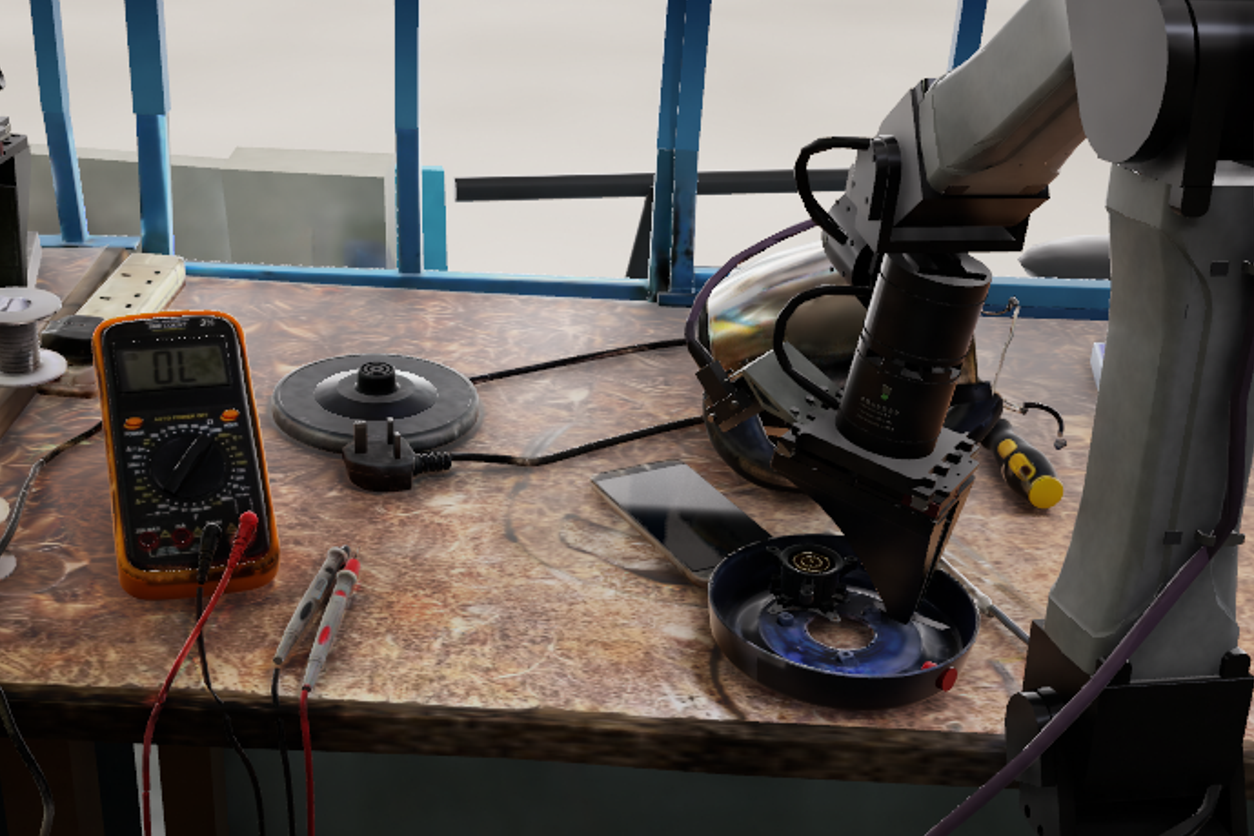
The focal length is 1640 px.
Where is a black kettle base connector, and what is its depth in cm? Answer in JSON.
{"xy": [816, 567], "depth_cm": 95.4}
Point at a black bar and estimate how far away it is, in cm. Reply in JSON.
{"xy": [621, 186], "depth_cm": 184.5}
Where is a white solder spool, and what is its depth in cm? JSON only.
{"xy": [10, 317], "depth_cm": 85.4}
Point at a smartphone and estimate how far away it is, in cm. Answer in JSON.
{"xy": [637, 496], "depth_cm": 107.0}
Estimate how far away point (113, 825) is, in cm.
204.2
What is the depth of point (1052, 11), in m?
0.674
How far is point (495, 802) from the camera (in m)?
1.637
